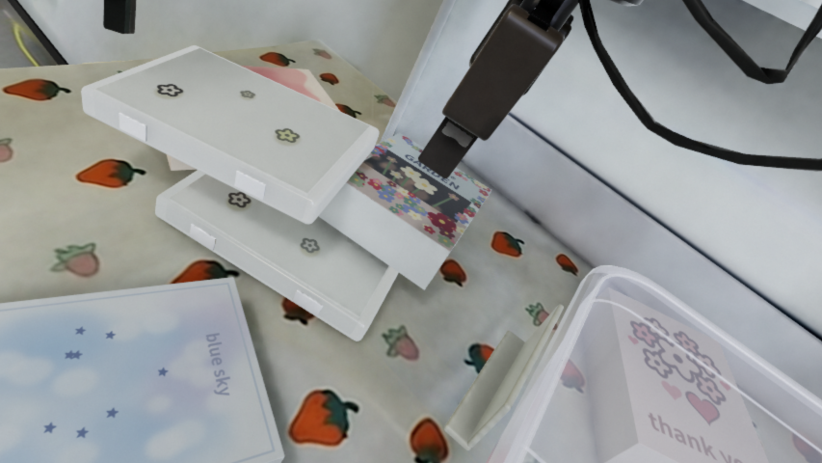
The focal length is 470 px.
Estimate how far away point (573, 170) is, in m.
0.553
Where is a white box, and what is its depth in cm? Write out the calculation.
Position in the image: (325, 149)
Opposite edges: (128, 69), (347, 179)
Apparent size = sqrt((347 - 128)^2 + (179 - 69)^2) = 245 px
Actual size ≈ 20.2 cm
Distance = focal length * actual size / apparent size = 470 * 20.2 / 245 = 38.8 cm
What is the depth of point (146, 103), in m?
0.353
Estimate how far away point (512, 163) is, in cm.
60.2
